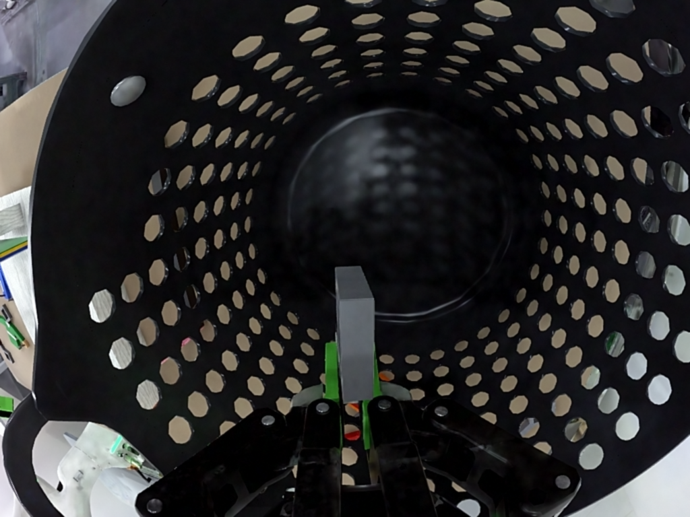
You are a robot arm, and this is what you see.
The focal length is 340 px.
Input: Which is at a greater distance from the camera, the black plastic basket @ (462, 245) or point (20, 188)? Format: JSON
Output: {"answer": "point (20, 188)"}
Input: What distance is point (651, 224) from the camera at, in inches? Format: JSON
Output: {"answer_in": 39.3}
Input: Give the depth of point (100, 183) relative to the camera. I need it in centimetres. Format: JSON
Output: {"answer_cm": 9.0}
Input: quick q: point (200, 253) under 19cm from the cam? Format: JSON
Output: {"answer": false}
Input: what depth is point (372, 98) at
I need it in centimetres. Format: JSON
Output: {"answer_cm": 21.8}
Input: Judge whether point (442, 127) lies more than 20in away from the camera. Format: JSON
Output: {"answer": false}
